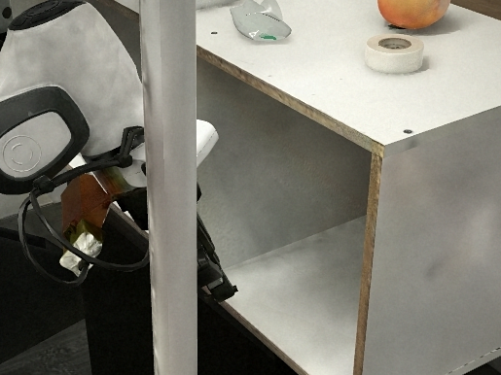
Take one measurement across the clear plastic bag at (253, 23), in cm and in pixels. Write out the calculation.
Real size ≈ 4.7 cm
Edge pixels: (239, 31), (280, 11)
Size in the image = √((280 - 239)² + (31 - 11)²) = 46 px
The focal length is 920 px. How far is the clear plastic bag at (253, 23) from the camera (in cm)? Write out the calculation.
Depth = focal length × real size / size in the image = 920 × 4.7 / 46 = 94.0 cm
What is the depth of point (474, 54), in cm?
89.5
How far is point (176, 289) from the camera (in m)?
0.63
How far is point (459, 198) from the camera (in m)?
0.83
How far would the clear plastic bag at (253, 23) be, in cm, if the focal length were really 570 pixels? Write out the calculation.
Depth = focal length × real size / size in the image = 570 × 4.7 / 46 = 58.2 cm
